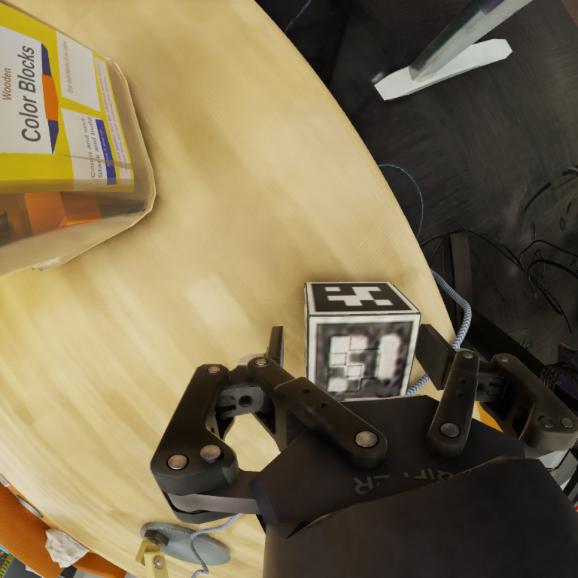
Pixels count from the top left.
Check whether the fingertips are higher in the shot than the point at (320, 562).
Yes.
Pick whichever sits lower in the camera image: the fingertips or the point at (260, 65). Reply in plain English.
In the camera image, the fingertips appear lower than the point at (260, 65).
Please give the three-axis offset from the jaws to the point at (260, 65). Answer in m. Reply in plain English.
The fingertips need to go 0.054 m left, 0.163 m up and 0.020 m forward.
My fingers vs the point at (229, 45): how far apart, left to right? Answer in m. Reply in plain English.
Looks like 0.074 m left.
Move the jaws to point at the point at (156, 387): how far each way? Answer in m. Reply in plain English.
0.144 m left and 0.065 m down, roughly.
